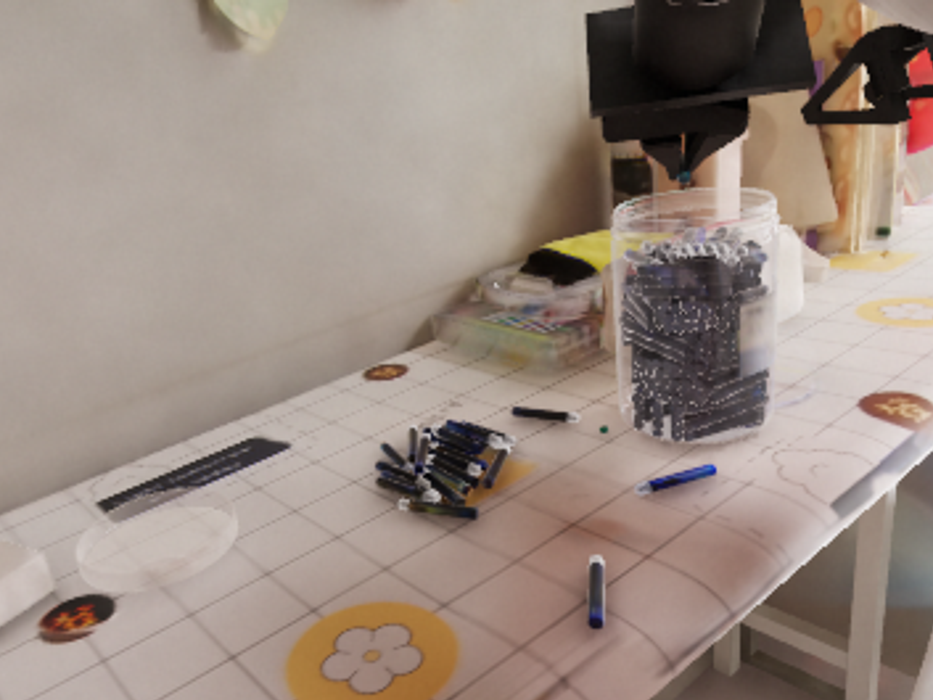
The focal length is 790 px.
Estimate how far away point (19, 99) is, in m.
0.526
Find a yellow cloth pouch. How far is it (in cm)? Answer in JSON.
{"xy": [588, 254], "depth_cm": 74.9}
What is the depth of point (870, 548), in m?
1.030
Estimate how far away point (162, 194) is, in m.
0.597
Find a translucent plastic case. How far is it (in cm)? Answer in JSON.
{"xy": [535, 299], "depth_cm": 71.4}
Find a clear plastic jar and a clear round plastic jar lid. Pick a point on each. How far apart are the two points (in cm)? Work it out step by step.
Clear plastic jar: at (717, 268), depth: about 46.5 cm
Clear round plastic jar lid: at (162, 540), depth: about 50.0 cm
Offset in the image plane: about 37.6 cm
Depth offset = 50.0 - 46.5 = 3.5 cm
Distance = sqrt(offset in the image plane^2 + depth offset^2) = sqrt(37.6^2 + 3.5^2) = 37.8 cm
